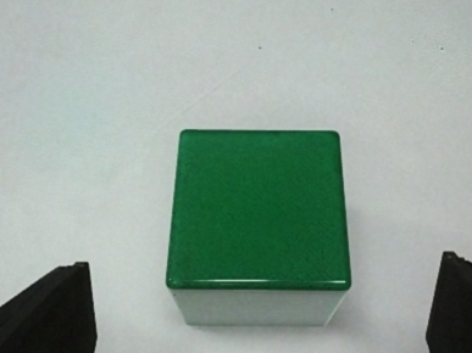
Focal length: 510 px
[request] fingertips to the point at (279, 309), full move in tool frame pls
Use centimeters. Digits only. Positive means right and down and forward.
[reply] 0.7, 2.5, 2.3
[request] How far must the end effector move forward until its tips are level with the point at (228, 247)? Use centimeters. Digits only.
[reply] 1.6
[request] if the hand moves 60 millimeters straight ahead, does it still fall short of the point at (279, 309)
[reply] No.
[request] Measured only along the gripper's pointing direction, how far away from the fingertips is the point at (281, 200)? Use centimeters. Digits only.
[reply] 2.7
